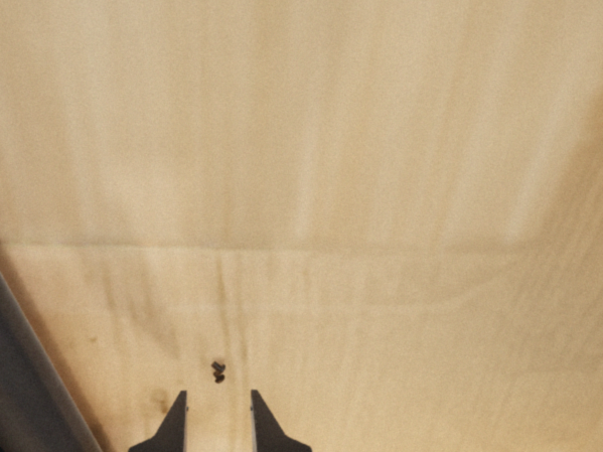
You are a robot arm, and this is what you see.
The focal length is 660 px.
Q1. I need the actual distance from the point at [415, 70] to the point at [105, 267], not the on-screen one. Measure in m. Digits only.
A1. 0.087

Q2. I need to know: is the point at [483, 431] over 0.4 m from the camera?
A2. No

Q3. How far away does the point at [105, 267] sit from the point where this was shot (m)? Digits only.
A3. 0.162

